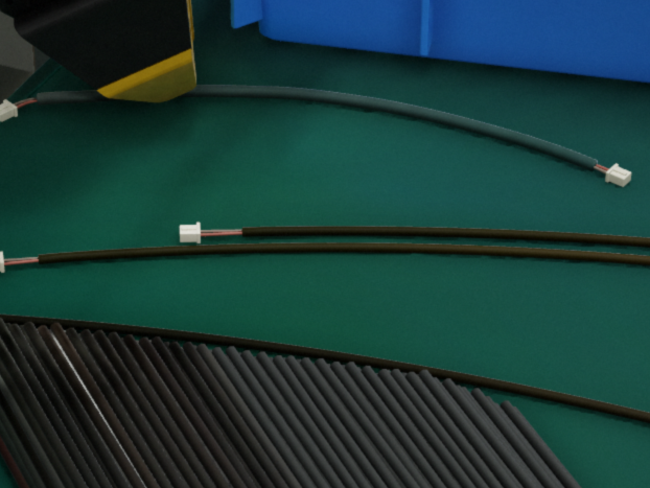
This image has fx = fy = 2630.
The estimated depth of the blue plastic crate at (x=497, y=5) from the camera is 92.9 cm.
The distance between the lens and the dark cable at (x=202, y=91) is 92.9 cm.
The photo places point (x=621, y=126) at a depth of 92.0 cm.
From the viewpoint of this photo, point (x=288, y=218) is 87.6 cm away.
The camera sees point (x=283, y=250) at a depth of 85.9 cm.
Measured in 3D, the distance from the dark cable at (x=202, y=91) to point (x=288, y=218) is 7.7 cm.
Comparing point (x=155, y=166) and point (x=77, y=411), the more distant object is point (x=155, y=166).
